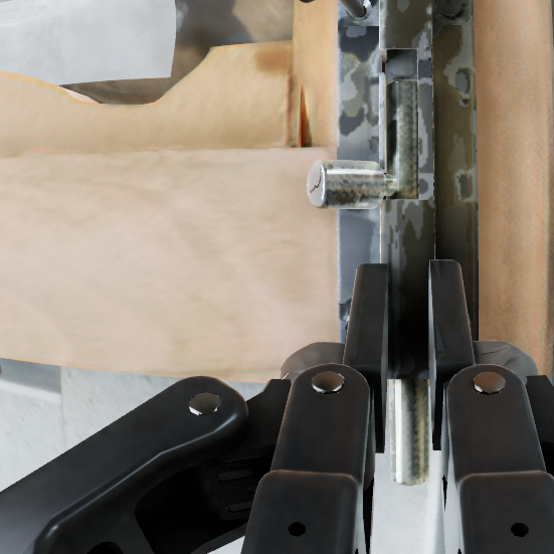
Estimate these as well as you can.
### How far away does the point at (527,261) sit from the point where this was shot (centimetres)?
roughly 13.2 cm

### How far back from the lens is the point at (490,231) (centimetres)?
roughly 13.3 cm

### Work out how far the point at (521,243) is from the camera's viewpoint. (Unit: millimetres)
roughly 132 mm

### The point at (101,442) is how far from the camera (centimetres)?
roughly 8.4 cm

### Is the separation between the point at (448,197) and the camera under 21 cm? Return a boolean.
true

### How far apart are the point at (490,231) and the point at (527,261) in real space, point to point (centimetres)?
roughly 1.2 cm

